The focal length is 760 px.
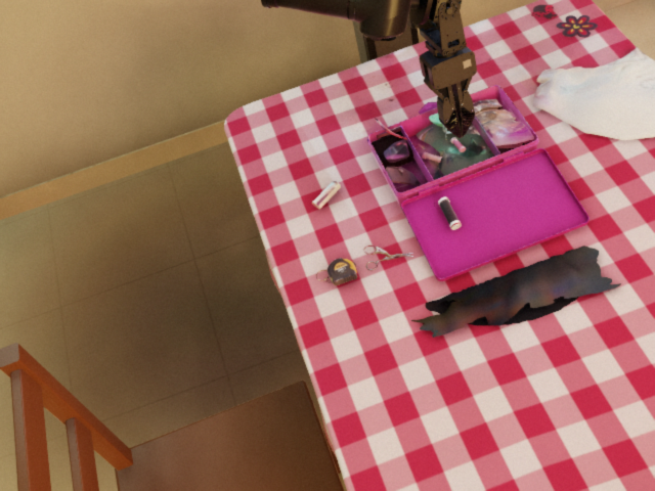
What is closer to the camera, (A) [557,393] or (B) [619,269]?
(A) [557,393]

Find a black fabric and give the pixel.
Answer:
(536, 299)

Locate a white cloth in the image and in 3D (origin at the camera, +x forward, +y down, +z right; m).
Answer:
[603,109], at (1.423, -0.254, 0.518)

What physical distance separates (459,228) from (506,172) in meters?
0.145

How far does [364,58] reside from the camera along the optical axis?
80.95 inches

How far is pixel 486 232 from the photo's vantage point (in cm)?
132.9

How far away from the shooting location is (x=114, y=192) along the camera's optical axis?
2.676 m

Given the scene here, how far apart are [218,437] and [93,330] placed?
93.7 cm

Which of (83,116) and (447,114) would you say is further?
(83,116)

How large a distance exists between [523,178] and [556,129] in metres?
0.154

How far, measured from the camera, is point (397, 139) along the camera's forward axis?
1471 mm

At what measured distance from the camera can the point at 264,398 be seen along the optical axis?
5.201ft

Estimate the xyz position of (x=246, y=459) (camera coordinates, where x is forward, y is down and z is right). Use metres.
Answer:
(1.513, 0.428, -0.162)

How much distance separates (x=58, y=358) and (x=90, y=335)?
0.375 ft

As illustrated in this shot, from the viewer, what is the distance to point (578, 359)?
3.838 feet

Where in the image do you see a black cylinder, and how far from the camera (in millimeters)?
(446,210), 1341 millimeters

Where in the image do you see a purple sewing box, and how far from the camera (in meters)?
(529, 210), 1.339 meters

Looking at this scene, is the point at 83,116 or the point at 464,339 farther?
the point at 83,116

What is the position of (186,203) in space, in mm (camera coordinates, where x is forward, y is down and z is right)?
(2580, -144, -479)

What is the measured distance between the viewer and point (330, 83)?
1.651m

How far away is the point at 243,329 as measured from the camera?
2235mm
